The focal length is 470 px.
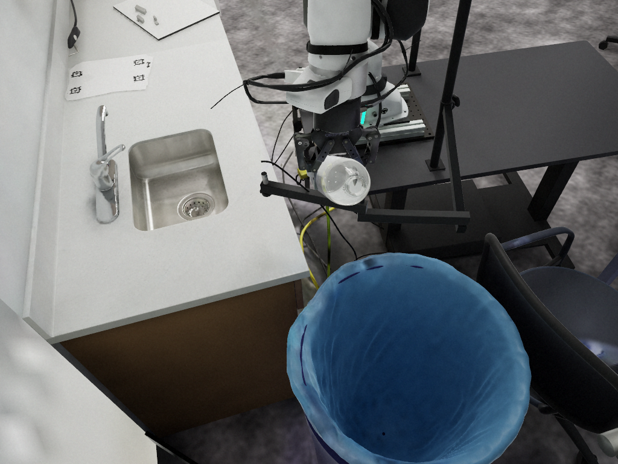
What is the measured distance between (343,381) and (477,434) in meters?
0.511

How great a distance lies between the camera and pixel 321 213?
2402 millimetres

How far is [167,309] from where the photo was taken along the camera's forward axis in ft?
3.693

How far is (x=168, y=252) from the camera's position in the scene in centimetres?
122.1

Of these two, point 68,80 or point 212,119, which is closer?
point 212,119

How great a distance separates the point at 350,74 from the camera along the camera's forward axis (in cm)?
65.6

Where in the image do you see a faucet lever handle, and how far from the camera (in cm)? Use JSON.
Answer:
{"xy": [96, 168], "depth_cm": 128.1}

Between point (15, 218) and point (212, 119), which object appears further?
point (212, 119)

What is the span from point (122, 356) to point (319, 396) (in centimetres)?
54.4

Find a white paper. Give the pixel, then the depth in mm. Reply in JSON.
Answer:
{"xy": [130, 67], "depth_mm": 1758}

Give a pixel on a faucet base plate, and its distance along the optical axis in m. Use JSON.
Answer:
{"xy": [111, 208], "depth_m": 1.308}

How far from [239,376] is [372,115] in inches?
37.71

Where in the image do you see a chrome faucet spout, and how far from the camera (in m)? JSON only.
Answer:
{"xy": [100, 111], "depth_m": 1.369}

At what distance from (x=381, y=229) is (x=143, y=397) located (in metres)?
1.248

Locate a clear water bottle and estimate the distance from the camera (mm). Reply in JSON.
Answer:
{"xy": [349, 177], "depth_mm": 652}

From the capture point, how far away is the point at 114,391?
138.6 centimetres

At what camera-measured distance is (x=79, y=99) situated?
64.89 inches

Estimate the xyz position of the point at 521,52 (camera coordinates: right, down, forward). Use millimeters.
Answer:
(845, -715, 1878)

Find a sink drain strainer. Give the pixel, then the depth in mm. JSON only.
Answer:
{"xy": [195, 214], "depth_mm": 1542}

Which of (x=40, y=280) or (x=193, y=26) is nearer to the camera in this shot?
(x=40, y=280)

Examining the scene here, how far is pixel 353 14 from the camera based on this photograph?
1.987 feet

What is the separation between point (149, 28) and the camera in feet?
6.297

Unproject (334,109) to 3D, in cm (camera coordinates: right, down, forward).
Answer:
(3.7, -18.1, 69.5)
